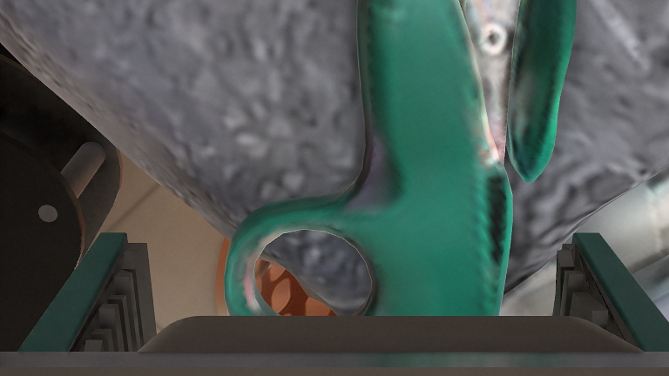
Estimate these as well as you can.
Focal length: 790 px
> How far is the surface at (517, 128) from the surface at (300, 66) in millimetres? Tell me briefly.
Approximately 35 millimetres.
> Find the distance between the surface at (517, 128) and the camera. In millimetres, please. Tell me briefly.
I'd say 120 millimetres.
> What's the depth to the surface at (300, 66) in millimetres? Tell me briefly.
Close to 125 millimetres.
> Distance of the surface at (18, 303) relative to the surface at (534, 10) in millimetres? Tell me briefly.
They're about 503 millimetres apart.
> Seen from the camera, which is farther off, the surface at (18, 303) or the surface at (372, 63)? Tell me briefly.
The surface at (18, 303) is the more distant one.
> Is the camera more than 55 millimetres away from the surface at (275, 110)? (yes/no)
Yes.
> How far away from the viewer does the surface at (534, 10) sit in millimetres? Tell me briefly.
113 millimetres or so.
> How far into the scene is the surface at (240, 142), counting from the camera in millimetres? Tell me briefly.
Estimated at 130 millimetres.
